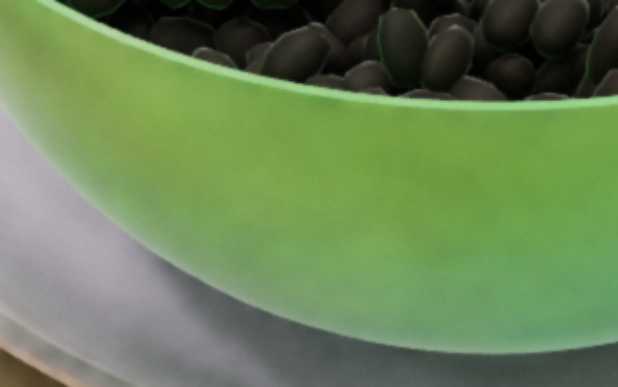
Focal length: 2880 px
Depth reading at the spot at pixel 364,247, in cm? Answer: 31.0 centimetres
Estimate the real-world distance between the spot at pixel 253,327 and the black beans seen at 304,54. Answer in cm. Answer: 3.5 centimetres
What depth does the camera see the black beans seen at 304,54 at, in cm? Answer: 36.5 centimetres
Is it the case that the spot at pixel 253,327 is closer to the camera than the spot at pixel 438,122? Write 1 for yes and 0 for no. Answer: 0
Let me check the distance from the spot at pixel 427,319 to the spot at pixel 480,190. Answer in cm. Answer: 3.1 centimetres
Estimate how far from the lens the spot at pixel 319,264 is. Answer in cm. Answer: 31.7 centimetres
